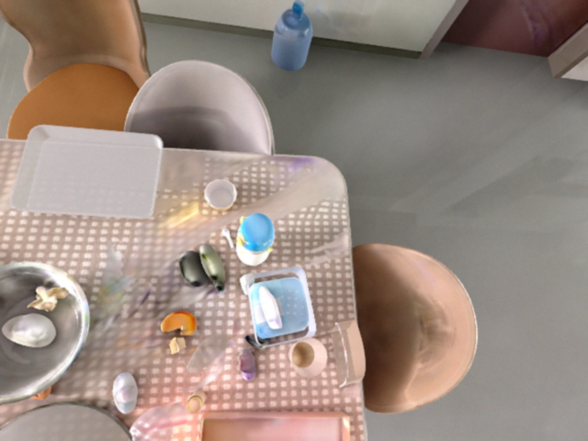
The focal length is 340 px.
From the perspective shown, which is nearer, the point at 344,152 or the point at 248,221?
the point at 248,221

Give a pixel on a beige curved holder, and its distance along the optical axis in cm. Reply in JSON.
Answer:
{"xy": [345, 342], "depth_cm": 72.5}

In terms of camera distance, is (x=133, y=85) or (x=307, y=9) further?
(x=307, y=9)

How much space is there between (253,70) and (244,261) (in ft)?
4.758

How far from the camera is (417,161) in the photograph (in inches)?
74.72

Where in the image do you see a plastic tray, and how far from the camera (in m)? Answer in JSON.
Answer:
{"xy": [80, 182], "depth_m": 0.827}

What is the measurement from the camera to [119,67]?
1.288 metres

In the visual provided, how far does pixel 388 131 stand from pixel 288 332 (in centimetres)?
148.3

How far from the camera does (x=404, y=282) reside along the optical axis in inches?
36.92

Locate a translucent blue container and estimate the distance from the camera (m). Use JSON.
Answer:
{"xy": [273, 307], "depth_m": 0.716}

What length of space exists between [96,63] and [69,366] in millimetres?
1101

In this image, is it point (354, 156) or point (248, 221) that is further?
point (354, 156)

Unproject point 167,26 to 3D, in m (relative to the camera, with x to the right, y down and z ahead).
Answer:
(-0.699, -1.076, 1.904)

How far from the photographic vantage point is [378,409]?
0.837 metres

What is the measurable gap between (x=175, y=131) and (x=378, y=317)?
0.843 metres

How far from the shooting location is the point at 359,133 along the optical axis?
189.2 centimetres

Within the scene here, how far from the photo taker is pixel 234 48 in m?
1.932

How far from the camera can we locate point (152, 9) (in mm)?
1831

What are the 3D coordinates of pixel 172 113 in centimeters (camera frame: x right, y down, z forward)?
(-34.6, -30.4, 97.7)

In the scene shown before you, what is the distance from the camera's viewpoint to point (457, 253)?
176.4 centimetres
